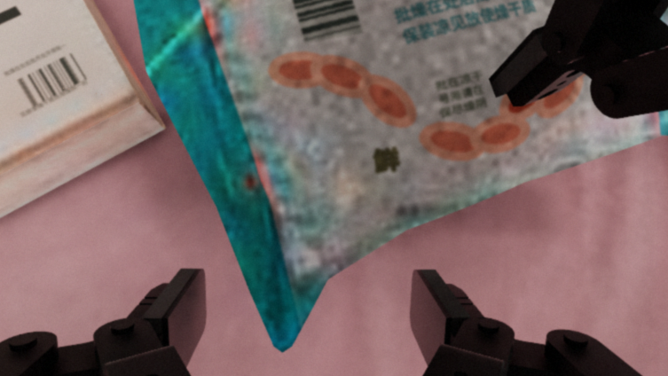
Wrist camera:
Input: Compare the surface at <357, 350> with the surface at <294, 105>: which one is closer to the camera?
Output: surface at <294, 105>
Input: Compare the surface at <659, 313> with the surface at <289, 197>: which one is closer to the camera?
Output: surface at <289, 197>
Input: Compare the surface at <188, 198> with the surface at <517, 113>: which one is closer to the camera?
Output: surface at <517, 113>
